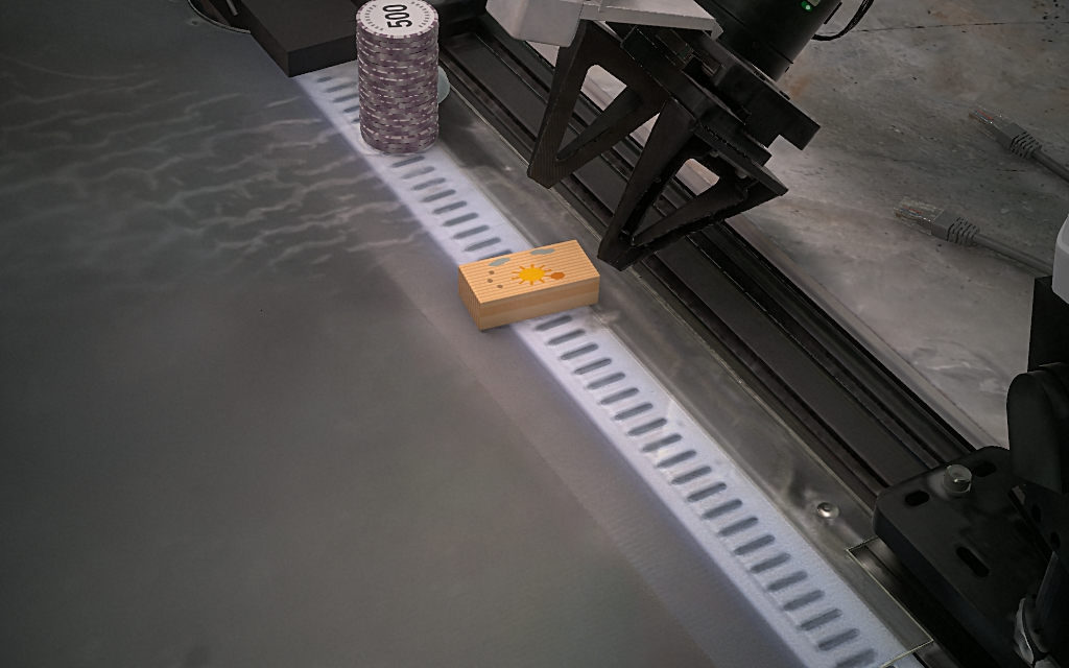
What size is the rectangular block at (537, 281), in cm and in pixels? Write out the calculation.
Actual size ≈ 6.2 cm
Edges: (462, 299), (596, 268)
Size in the image = √((596 - 462)² + (299 - 268)²) = 138 px
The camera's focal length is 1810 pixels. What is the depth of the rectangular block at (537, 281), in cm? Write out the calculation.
Depth = focal length · actual size / size in the image = 1810 · 6.2 / 138 = 81.3 cm
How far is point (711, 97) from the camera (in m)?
0.729
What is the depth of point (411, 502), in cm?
73.1
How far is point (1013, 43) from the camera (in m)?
1.028
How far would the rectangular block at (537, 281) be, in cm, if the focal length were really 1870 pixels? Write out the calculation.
Depth = focal length · actual size / size in the image = 1870 · 6.2 / 138 = 84.0 cm
